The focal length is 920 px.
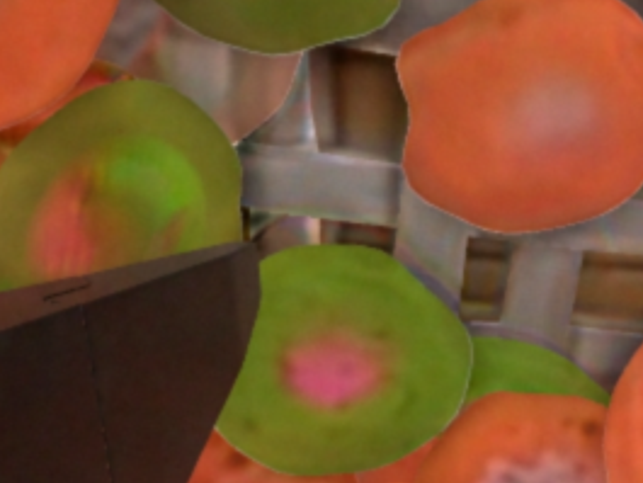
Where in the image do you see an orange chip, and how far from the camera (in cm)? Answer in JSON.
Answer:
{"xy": [568, 61], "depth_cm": 18.6}

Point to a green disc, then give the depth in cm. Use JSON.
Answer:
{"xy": [328, 331], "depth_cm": 22.2}

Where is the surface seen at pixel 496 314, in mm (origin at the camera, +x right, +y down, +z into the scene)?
(47, 19, 247)

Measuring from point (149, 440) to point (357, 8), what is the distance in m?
0.105

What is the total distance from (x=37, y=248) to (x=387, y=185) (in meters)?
0.076

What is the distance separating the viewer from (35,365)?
0.088 meters

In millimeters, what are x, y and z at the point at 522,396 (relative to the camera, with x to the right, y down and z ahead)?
(52, 40, 238)

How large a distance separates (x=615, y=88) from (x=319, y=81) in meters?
0.069

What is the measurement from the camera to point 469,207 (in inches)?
8.26

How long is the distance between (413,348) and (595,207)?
55 mm

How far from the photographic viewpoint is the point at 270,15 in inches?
7.43

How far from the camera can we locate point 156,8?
195mm

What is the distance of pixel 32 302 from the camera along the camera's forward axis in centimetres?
9.7

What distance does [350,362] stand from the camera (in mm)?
226

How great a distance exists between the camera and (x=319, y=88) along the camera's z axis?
21.7cm

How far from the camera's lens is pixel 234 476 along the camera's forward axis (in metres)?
0.241
